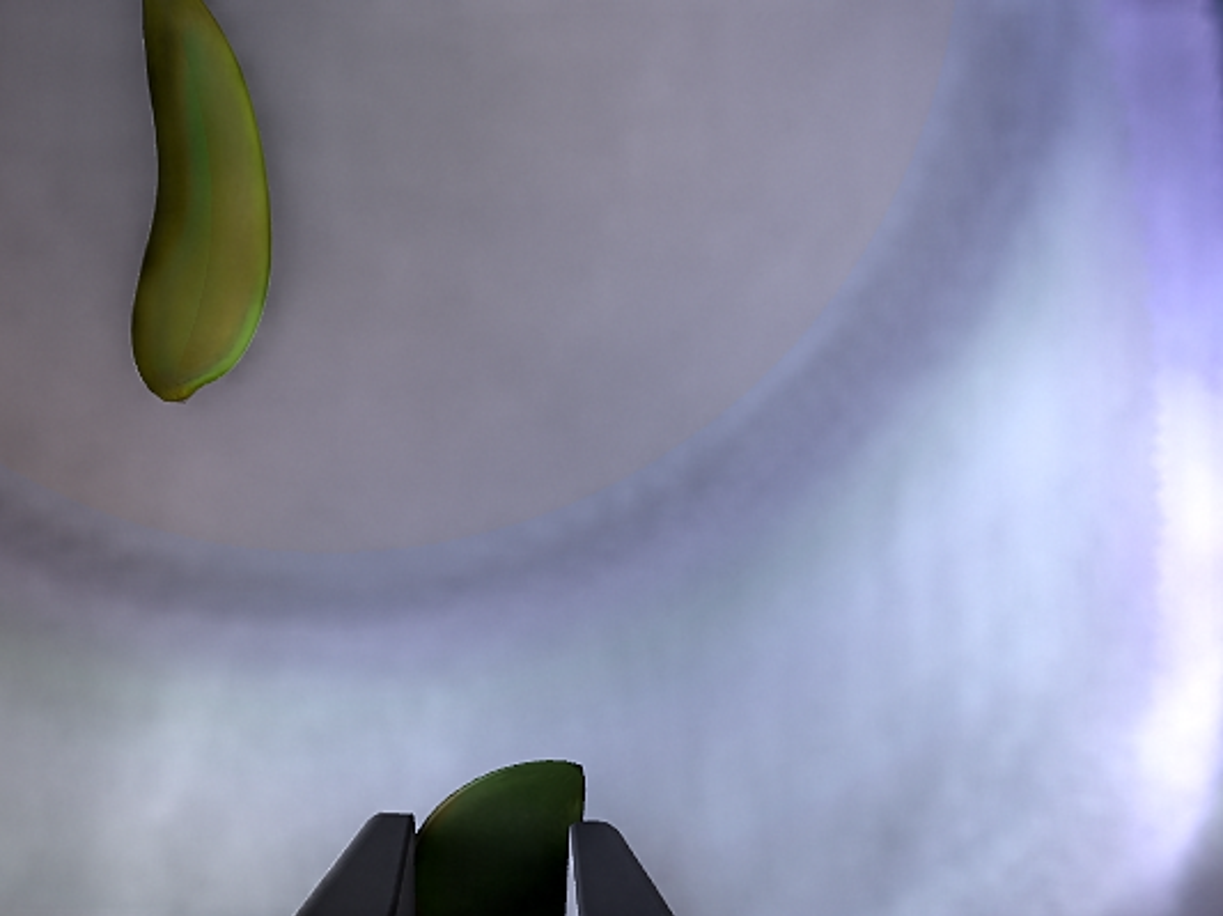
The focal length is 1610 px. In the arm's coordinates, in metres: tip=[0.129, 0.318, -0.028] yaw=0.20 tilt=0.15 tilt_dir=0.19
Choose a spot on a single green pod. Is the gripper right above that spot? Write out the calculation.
Single green pod: at (221, 260)
Spot straight below the gripper: (411, 433)
Error right in the image: about -0.019 m
Error up in the image: about 0.022 m
Image right, in the arm's axes = (cos(yaw), sin(yaw)) = (cos(0.20), sin(0.20)) = (0.980, 0.199)
Image up, in the arm's axes = (-sin(yaw), cos(yaw)) = (-0.199, 0.980)
Move = error right * image right + error up * image up = -0.019 * (0.980, 0.199) + 0.022 * (-0.199, 0.980) = (-0.023, 0.018) m
Goal = tip + move = (0.129, 0.318) + (-0.023, 0.018) = (0.106, 0.336) m
Length of the move = sqrt((-0.023)^2 + 0.018^2) = 0.029 m
Lined up (within 0.02 m)? 0.029 >= 0.02, so no
